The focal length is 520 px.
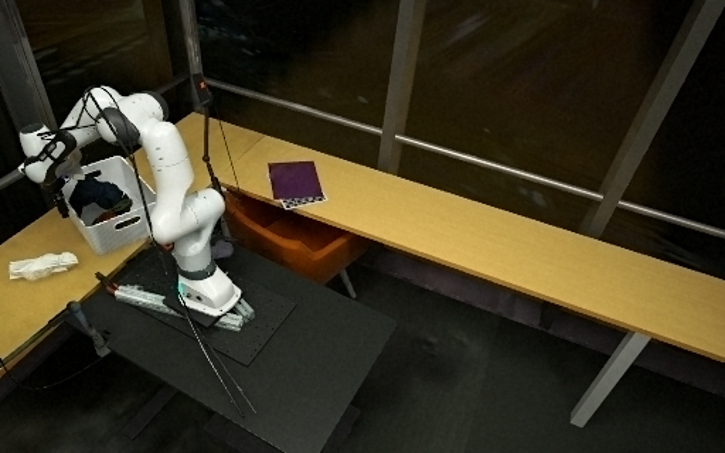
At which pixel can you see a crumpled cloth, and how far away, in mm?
(46, 262), 1873 mm

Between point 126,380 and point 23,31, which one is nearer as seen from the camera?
point 23,31

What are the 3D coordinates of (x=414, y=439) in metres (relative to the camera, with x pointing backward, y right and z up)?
(-2.351, 0.236, -0.971)

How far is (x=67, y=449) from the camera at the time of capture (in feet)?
7.130

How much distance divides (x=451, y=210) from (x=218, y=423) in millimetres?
1396

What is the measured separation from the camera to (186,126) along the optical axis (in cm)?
274.8

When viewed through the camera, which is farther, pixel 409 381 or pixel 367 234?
pixel 409 381

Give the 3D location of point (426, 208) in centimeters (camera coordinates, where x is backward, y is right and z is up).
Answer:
(-241.8, 30.2, 8.3)

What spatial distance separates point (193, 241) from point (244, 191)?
30.52 inches

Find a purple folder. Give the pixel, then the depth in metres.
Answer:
(302,176), 2.506 metres

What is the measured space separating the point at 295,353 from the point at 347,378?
0.655ft

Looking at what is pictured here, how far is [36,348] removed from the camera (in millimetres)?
2479

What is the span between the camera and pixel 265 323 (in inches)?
71.37

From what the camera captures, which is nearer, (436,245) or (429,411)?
(436,245)

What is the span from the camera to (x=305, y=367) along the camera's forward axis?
5.622 ft

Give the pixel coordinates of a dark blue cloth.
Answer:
(91, 193)

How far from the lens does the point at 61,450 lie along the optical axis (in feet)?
7.109

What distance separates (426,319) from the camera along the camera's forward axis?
2.883 meters

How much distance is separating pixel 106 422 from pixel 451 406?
1.570 m

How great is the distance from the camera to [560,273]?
2.173 metres

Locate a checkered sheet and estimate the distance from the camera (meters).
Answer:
(293, 204), 2.344 meters
